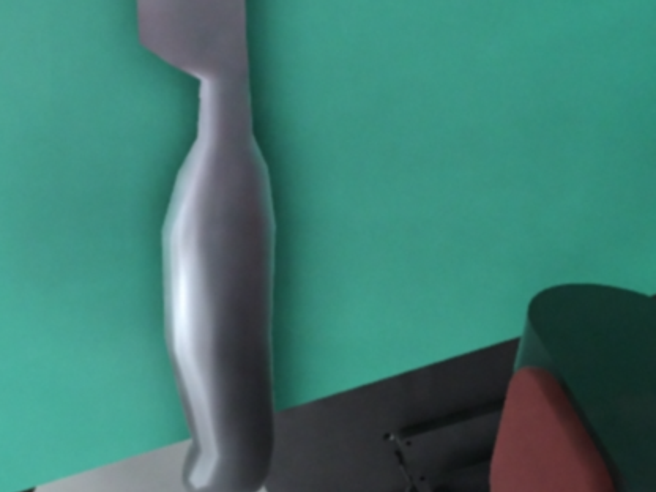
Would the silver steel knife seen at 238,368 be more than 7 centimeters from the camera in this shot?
yep
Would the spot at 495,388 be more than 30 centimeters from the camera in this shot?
yep
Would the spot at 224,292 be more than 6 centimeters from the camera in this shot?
yep
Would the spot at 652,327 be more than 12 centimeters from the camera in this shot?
nope
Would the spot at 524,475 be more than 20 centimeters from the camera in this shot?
nope
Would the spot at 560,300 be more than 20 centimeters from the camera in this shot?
nope
